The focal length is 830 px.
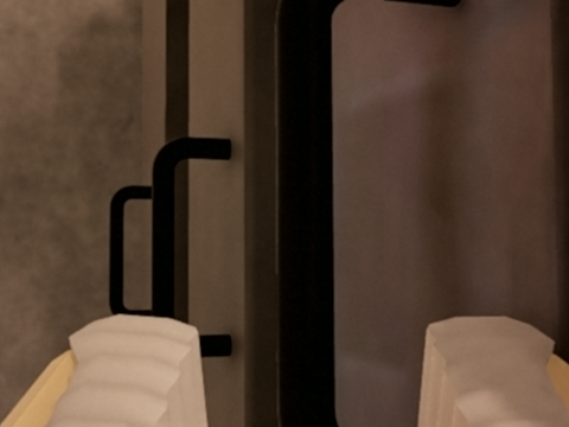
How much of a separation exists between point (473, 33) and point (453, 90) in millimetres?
12

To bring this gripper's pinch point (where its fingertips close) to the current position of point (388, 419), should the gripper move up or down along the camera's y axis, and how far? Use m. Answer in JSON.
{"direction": "down", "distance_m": 0.028}

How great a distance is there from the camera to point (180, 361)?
0.343ft

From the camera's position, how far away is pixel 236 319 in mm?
365

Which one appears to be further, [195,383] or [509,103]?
[509,103]

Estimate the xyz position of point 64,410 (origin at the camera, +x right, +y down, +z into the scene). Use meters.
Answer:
(-0.024, 0.022, 0.093)

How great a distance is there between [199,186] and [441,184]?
303 mm

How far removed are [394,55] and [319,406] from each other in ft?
0.27

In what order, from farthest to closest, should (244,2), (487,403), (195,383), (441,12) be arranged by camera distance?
(244,2), (441,12), (195,383), (487,403)

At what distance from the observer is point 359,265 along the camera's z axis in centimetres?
20.1

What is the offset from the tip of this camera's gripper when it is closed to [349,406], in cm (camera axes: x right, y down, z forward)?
(1.2, 3.0, 8.6)

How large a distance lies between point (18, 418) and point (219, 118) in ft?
1.04

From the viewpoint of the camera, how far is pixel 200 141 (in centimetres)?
37.6

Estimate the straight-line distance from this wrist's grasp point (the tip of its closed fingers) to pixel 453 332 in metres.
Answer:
0.02

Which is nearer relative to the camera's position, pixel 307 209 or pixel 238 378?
pixel 307 209

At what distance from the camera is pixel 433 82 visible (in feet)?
0.54

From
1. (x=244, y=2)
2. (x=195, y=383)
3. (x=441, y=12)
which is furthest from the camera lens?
(x=244, y=2)

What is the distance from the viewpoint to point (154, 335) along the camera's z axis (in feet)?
0.35

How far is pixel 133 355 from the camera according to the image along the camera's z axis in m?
0.10

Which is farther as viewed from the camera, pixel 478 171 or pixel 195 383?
pixel 478 171

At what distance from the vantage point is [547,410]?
90 mm

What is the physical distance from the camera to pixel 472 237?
14.8 cm

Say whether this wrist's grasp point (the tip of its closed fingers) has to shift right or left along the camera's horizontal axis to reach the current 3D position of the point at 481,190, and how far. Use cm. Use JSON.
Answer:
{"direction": "right", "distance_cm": 3.1}

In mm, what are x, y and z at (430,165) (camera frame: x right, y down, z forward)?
(29, -10, 165)

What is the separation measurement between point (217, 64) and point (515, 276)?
0.30m

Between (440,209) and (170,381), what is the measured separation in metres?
0.08

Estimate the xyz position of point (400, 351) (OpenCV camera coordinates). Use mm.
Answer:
(25, 30, 178)
